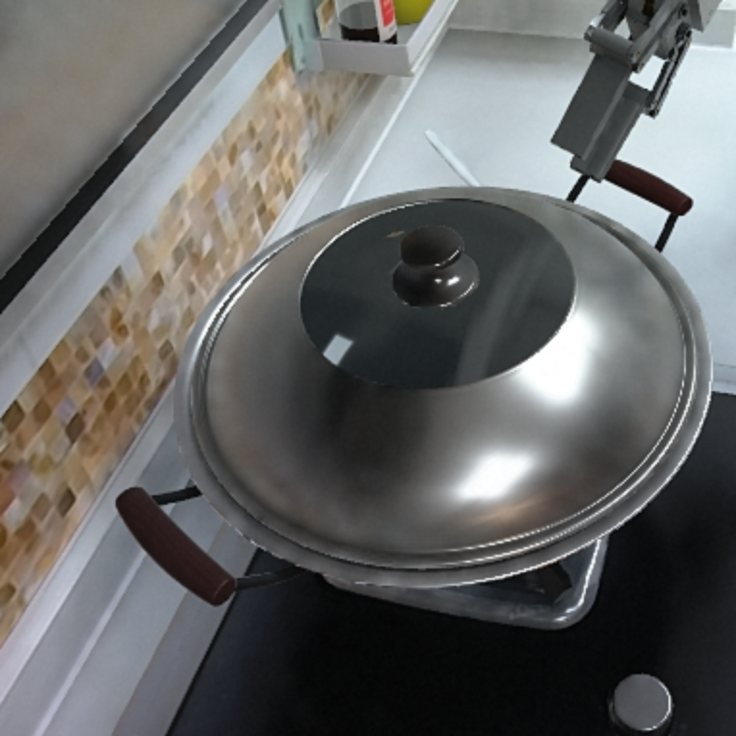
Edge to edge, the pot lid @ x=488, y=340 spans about 14.3 inches.
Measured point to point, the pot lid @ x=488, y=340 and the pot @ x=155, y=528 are 9.3 inches apart.
